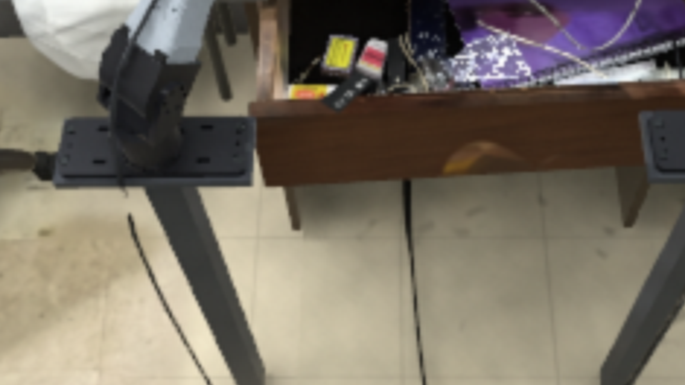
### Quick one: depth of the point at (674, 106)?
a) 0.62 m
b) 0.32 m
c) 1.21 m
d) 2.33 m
c)

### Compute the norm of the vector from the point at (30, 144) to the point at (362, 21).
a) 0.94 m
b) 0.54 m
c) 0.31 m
a)

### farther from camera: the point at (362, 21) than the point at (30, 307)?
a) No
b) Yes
a)

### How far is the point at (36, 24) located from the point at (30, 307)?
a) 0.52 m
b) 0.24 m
a)

